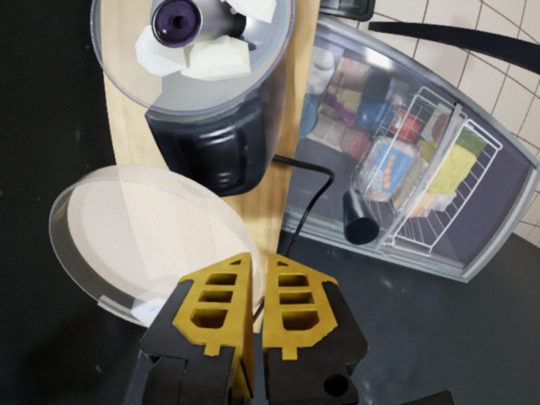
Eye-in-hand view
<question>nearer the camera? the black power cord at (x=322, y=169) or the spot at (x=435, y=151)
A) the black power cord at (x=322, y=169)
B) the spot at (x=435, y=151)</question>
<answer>A</answer>
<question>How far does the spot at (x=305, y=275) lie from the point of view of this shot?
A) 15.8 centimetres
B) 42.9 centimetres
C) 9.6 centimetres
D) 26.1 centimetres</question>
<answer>C</answer>
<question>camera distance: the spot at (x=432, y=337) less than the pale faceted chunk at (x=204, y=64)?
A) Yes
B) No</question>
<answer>B</answer>
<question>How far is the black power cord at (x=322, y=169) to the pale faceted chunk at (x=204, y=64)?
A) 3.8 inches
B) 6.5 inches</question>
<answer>B</answer>
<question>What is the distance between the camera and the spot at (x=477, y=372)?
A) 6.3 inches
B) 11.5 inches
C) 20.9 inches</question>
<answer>C</answer>
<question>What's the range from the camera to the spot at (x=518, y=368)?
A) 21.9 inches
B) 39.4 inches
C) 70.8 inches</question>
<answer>A</answer>
